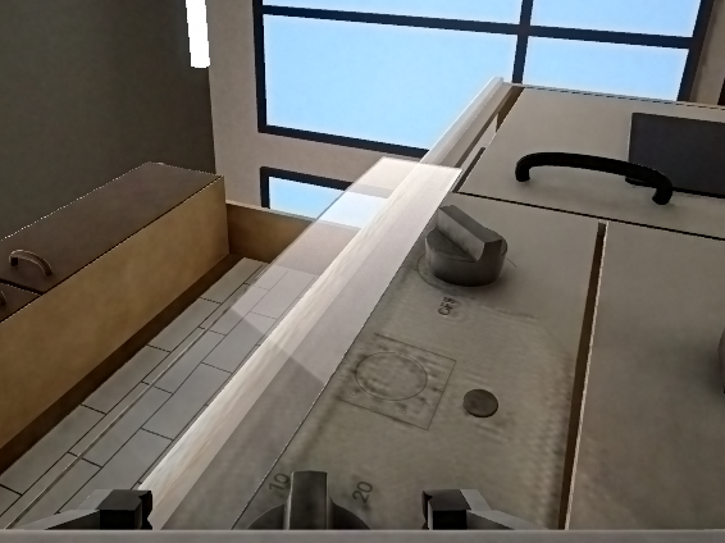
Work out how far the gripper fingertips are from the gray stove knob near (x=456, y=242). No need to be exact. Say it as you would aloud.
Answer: Seventeen centimetres.
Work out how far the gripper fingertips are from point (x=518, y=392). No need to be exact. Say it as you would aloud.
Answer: Eleven centimetres.
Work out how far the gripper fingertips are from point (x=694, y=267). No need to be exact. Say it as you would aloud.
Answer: Twenty-five centimetres.
